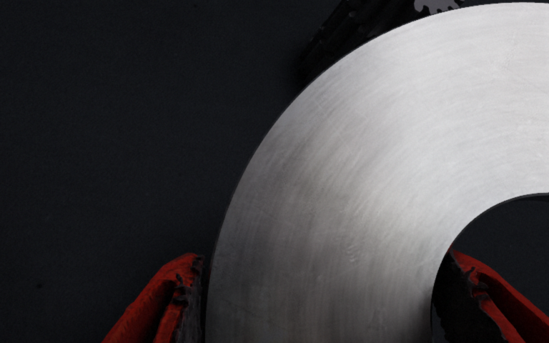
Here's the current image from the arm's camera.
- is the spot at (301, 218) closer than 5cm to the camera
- No.
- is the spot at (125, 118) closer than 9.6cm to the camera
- No.
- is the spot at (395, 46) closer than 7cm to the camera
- No.
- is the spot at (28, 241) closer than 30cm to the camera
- Yes.
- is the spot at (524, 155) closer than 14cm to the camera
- Yes.
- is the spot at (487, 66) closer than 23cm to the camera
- Yes.
